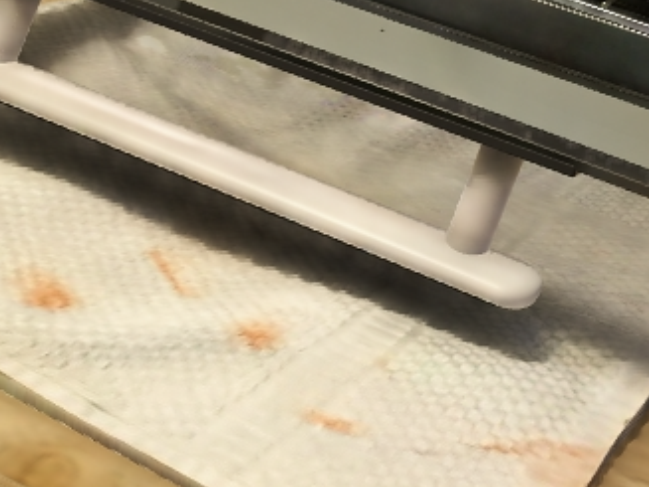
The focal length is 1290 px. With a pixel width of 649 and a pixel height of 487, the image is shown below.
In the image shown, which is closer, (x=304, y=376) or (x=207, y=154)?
(x=304, y=376)

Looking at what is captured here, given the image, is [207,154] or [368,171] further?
[368,171]

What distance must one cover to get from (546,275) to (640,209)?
0.260 ft

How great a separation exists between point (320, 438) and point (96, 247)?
0.325ft

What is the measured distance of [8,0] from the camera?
388mm

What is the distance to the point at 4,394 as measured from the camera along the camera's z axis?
0.30 m

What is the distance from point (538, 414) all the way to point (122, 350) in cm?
10.4

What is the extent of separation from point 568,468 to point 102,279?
13.2 centimetres

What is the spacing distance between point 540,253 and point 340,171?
0.07 metres

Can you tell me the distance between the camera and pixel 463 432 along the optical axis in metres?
0.31

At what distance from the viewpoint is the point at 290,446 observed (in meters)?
0.29

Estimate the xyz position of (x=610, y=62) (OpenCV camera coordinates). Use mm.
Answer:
(110, -69, 496)

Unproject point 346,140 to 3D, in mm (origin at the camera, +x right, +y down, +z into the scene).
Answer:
(8, -36, 452)

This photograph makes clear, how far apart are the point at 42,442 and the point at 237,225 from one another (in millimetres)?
116

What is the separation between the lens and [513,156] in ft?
1.11

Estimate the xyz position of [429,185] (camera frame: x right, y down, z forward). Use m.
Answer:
(0.035, -0.019, 0.430)

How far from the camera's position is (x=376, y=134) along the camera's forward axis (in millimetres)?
461

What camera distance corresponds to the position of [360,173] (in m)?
0.43

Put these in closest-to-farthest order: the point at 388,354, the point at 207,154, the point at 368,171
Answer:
the point at 388,354 < the point at 207,154 < the point at 368,171

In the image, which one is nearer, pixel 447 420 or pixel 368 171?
pixel 447 420

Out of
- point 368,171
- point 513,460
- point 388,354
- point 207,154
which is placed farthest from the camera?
point 368,171

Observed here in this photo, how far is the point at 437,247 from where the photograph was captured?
1.119 ft

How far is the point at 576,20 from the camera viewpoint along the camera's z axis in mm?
498
